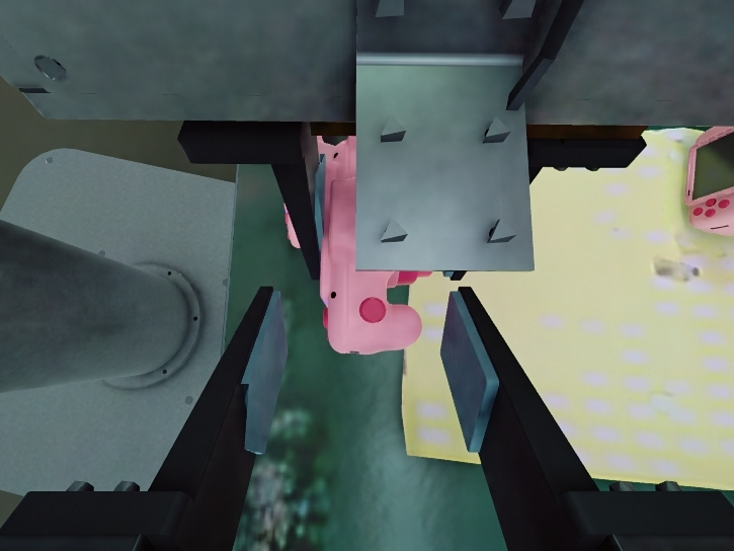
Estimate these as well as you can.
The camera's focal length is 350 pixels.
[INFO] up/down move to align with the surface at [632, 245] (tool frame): 0.04 m down
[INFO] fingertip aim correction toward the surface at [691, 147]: 0.25 m to the right, then 0.02 m up
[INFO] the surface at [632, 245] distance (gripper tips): 0.23 m
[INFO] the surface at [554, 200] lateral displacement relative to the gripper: 0.14 m to the right
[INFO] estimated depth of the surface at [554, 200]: 0.26 m
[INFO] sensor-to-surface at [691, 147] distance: 0.26 m
